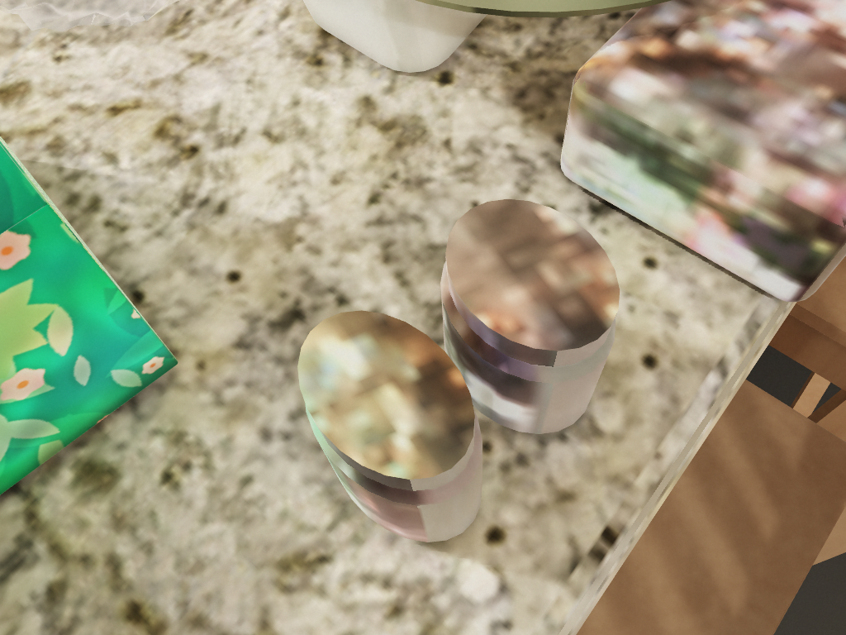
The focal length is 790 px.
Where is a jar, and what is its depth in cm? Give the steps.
Position in the image: (382, 377)
Opposite edges: (326, 457), (469, 391)
Apparent span = √((469 − 326)² + (457 − 391)²) = 157 px
True span ≈ 4.0 cm
Depth = focal length × true span / apparent span = 790 × 4.0 / 157 = 20.1 cm
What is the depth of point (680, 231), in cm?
26.1
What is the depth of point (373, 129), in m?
0.301
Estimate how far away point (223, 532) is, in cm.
23.7
